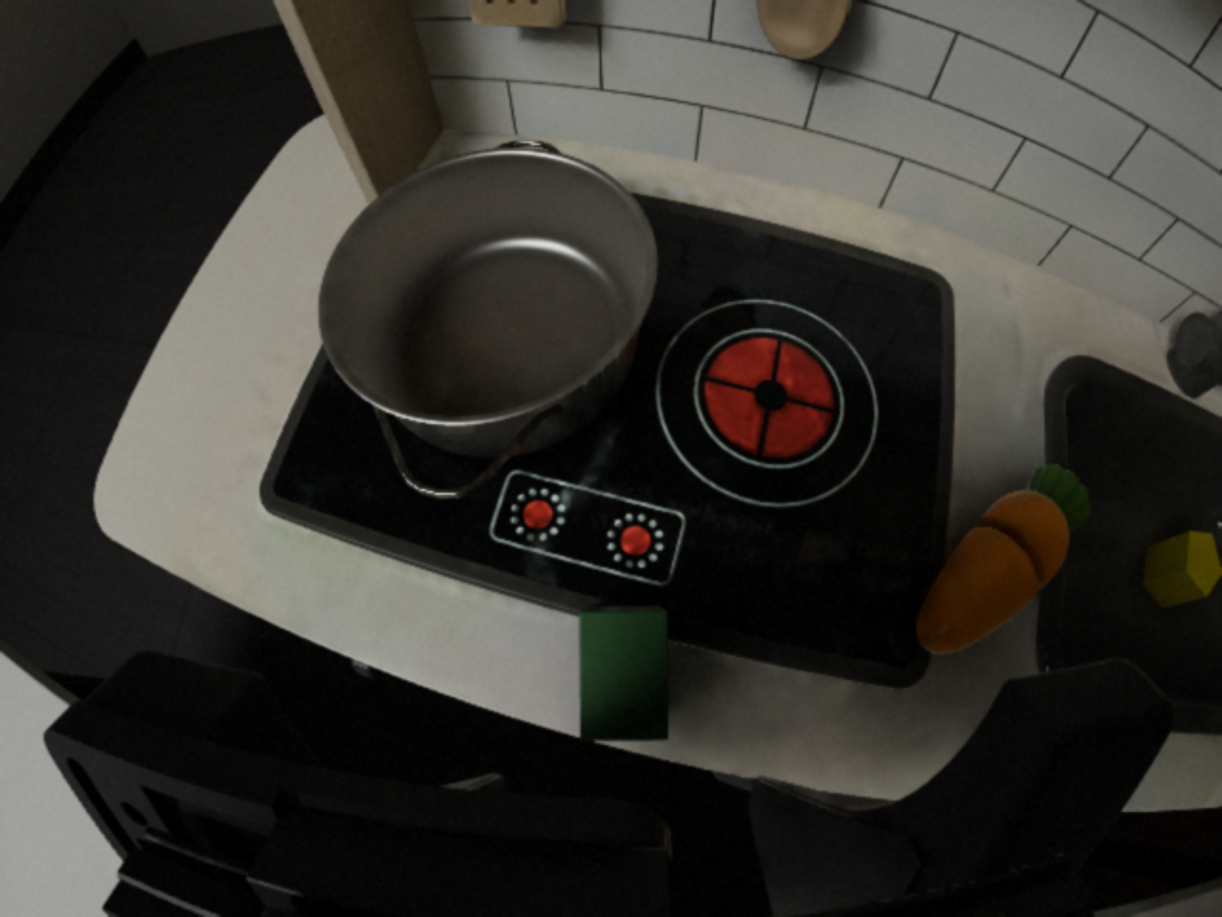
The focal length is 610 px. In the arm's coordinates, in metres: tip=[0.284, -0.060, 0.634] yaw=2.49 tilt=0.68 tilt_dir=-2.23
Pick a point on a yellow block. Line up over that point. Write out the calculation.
Yellow block: pixel (1167, 572)
Where the gripper would land: (626, 696)
Gap right in the image: about 0.313 m
Gap up in the image: about 0.059 m
Image right, in the arm's axes = (cos(yaw), sin(yaw)) = (cos(2.49), sin(2.49)) = (-0.795, 0.606)
Image up, in the arm's axes = (-sin(yaw), cos(yaw)) = (-0.606, -0.795)
Move = gap right * image right + gap up * image up = 0.313 * (-0.795, 0.606) + 0.059 * (-0.606, -0.795) = (-0.285, 0.143) m
Target = tip + move = (0.284, -0.060) + (-0.285, 0.143) = (-0.001, 0.083) m
Distance to move = sqrt((-0.285)^2 + 0.143^2) = 0.319 m
Already lined up (within 0.02 m)? 0.319 >= 0.02, so no
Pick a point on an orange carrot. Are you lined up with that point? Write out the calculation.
Orange carrot: pixel (986, 583)
Where the gripper would land: (626, 696)
Gap right in the image: about 0.123 m
Gap up in the image: about 0.056 m
Image right, in the arm's axes = (cos(yaw), sin(yaw)) = (cos(2.49), sin(2.49)) = (-0.795, 0.606)
Image up, in the arm's axes = (-sin(yaw), cos(yaw)) = (-0.606, -0.795)
Move = gap right * image right + gap up * image up = 0.123 * (-0.795, 0.606) + 0.056 * (-0.606, -0.795) = (-0.132, 0.030) m
Target = tip + move = (0.284, -0.060) + (-0.132, 0.030) = (0.152, -0.030) m
Distance to move = sqrt((-0.132)^2 + 0.030^2) = 0.135 m
Lined up (within 0.02 m)? 0.135 >= 0.02, so no
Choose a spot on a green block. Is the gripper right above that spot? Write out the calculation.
Green block: pixel (608, 673)
Where the gripper would land: (626, 696)
Gap right in the image: about -0.006 m
Gap up in the image: about 0.033 m
Image right, in the arm's axes = (cos(yaw), sin(yaw)) = (cos(2.49), sin(2.49)) = (-0.795, 0.606)
Image up, in the arm's axes = (-sin(yaw), cos(yaw)) = (-0.606, -0.795)
Move = gap right * image right + gap up * image up = -0.006 * (-0.795, 0.606) + 0.033 * (-0.606, -0.795) = (-0.015, -0.030) m
Target = tip + move = (0.284, -0.060) + (-0.015, -0.030) = (0.269, -0.090) m
Distance to move = sqrt((-0.015)^2 + (-0.030)^2) = 0.034 m
Lined up (within 0.02 m)? 0.034 >= 0.02, so no
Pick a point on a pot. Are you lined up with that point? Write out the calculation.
Pot: pixel (510, 256)
Where the gripper would land: (626, 696)
Gap right in the image: about -0.054 m
Gap up in the image: about 0.208 m
Image right, in the arm's axes = (cos(yaw), sin(yaw)) = (cos(2.49), sin(2.49)) = (-0.795, 0.606)
Image up, in the arm's axes = (-sin(yaw), cos(yaw)) = (-0.606, -0.795)
Move = gap right * image right + gap up * image up = -0.054 * (-0.795, 0.606) + 0.208 * (-0.606, -0.795) = (-0.083, -0.198) m
Target = tip + move = (0.284, -0.060) + (-0.083, -0.198) = (0.201, -0.258) m
Distance to move = sqrt((-0.083)^2 + (-0.198)^2) = 0.215 m
Lined up (within 0.02 m)? 0.215 >= 0.02, so no
